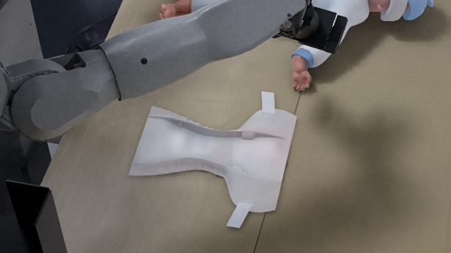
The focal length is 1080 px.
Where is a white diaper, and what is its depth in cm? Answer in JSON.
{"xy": [264, 154], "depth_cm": 195.5}
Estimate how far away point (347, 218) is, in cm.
186.8
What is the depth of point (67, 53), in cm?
255.3
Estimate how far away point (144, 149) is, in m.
1.978
